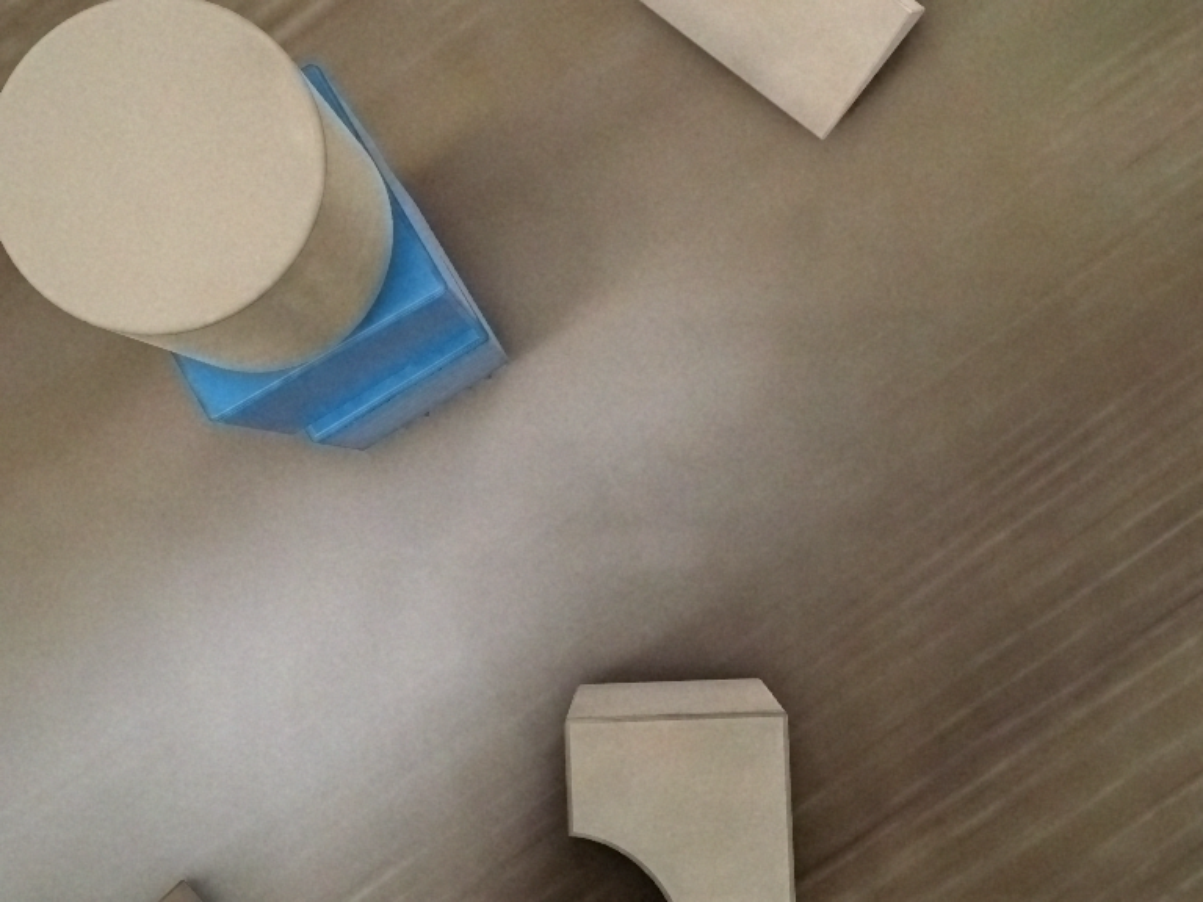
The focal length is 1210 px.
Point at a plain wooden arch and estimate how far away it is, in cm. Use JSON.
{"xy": [655, 754], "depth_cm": 16.0}
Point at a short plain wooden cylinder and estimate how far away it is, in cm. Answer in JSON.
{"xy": [191, 107], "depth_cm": 10.4}
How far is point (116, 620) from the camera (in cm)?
19.1
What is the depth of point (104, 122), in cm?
10.4
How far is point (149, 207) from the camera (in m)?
0.104
